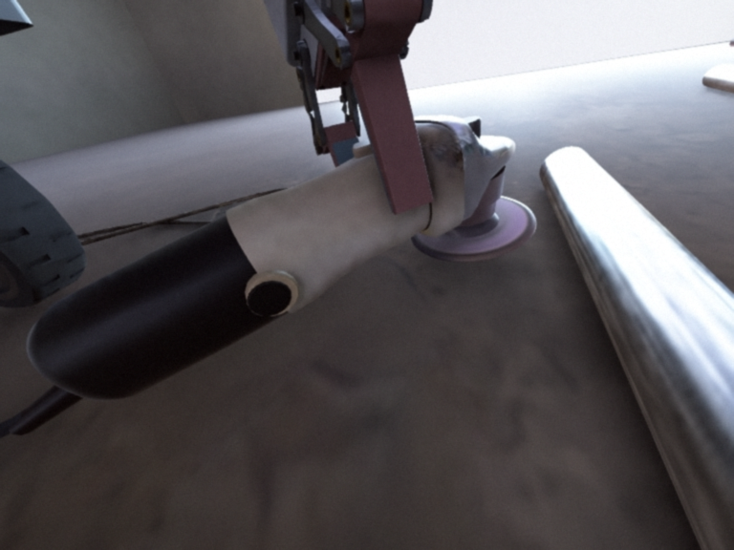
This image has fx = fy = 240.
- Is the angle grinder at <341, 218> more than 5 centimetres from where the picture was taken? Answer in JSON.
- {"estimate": true}
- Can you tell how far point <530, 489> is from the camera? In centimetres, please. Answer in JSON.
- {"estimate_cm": 9.5}
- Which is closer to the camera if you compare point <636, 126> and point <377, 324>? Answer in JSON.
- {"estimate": "point <377, 324>"}
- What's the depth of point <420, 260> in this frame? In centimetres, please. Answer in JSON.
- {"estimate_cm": 21.8}
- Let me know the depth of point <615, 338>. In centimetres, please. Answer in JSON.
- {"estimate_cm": 11.8}
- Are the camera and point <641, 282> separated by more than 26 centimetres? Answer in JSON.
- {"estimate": false}
